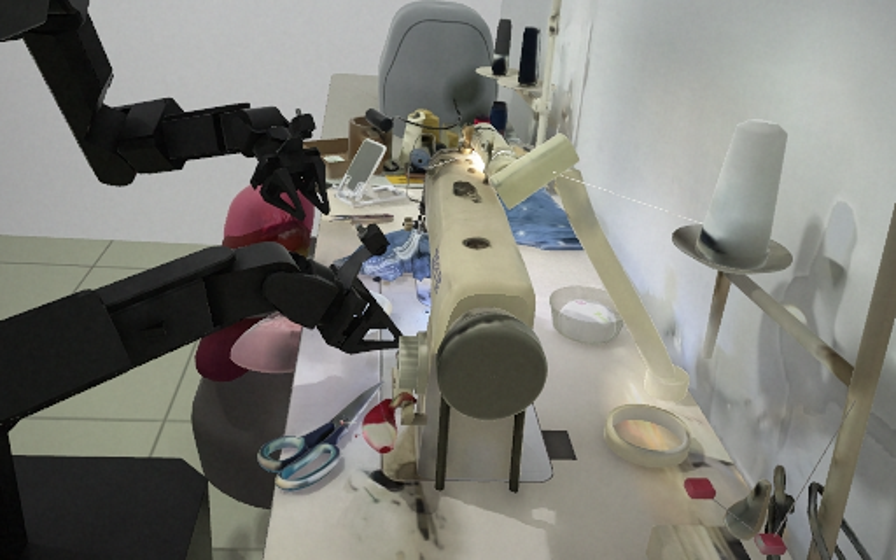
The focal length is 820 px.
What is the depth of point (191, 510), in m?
1.460
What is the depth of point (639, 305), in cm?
96.7
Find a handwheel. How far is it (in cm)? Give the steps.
Pixel: (494, 368)
Endpoints: (449, 326), (529, 405)
Span in the image = √((529 − 449)² + (405 − 326)²) = 112 px
Real span ≈ 10.0 cm
Depth = focal length × real span / span in the image = 820 × 10.0 / 112 = 73.2 cm
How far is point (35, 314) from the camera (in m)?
0.719
